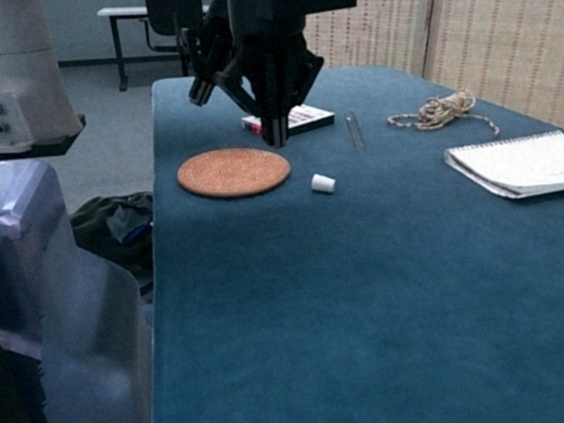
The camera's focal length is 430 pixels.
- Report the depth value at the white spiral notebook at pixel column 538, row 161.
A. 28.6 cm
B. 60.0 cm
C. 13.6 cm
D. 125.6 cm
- B
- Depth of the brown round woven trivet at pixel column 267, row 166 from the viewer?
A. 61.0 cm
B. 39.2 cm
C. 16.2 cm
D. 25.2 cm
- A
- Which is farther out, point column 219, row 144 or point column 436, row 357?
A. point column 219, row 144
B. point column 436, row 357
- A
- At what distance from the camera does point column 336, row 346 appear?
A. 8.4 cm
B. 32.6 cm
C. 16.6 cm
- B
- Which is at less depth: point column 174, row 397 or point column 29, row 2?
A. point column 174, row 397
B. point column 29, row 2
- A
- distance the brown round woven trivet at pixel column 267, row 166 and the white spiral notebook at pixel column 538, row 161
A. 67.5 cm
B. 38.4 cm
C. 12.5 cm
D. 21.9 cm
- B
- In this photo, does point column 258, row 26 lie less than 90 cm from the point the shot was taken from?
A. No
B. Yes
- B
